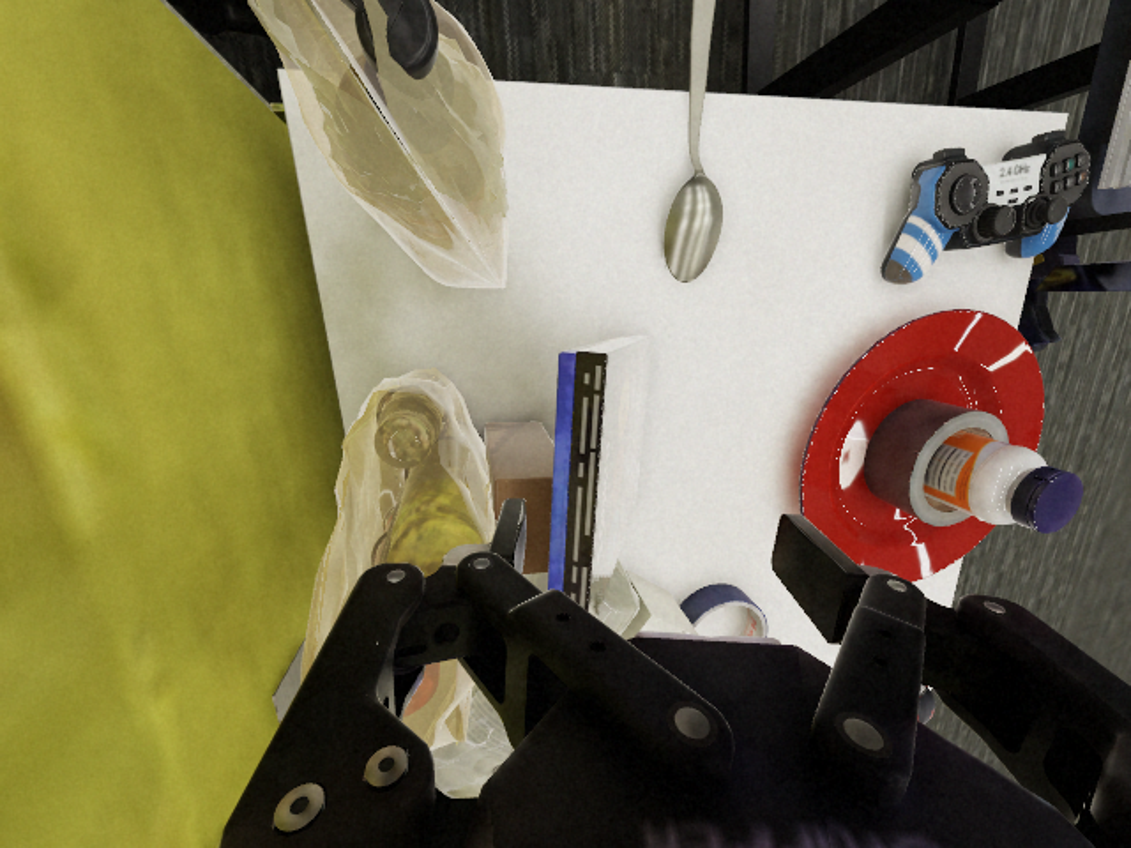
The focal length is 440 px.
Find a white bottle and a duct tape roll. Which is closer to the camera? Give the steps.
White bottle: pixel (988, 470), depth ≈ 33.1 cm
Duct tape roll: pixel (907, 424), depth ≈ 38.0 cm
Depths: 33.1 < 38.0
Answer: white bottle
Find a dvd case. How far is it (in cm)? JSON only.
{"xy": [596, 378], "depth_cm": 17.6}
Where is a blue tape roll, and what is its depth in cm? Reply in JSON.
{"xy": [718, 594], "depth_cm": 39.8}
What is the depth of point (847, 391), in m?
0.365
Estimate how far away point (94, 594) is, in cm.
13.2
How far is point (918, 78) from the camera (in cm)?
108.7
